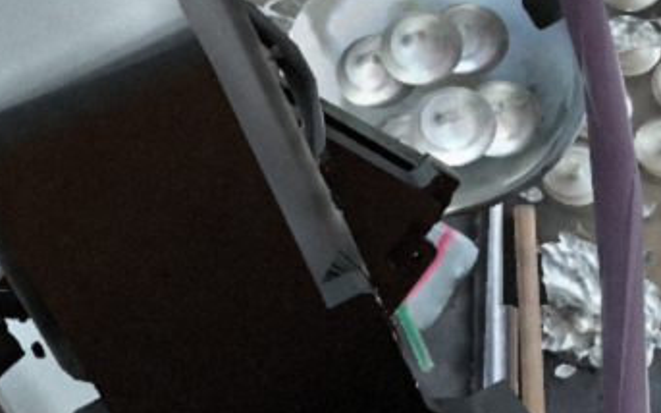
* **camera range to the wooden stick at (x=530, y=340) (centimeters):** 52.1
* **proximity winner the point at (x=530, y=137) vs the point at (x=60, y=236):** point at (x=60, y=236)
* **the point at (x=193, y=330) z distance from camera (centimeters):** 19.4
